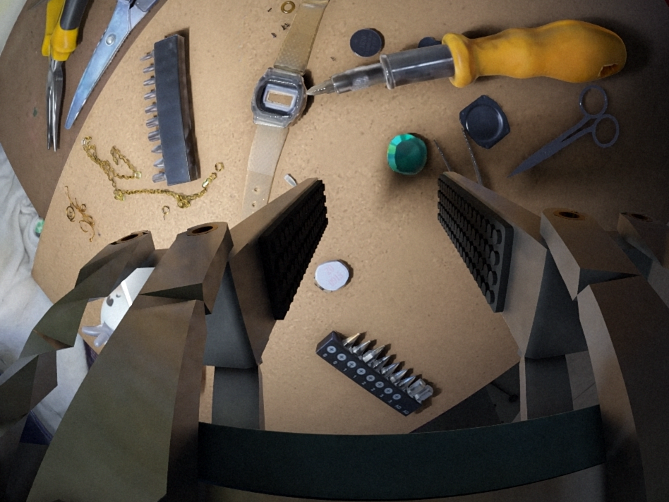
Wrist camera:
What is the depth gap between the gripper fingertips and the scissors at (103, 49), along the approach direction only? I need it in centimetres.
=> 4.2
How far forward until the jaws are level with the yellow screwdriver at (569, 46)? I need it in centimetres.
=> 1.4
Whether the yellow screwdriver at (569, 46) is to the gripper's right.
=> Yes
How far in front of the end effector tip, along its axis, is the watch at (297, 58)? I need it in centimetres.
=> 3.9
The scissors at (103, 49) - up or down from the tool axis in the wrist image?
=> up
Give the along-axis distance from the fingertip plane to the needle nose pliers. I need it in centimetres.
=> 3.4
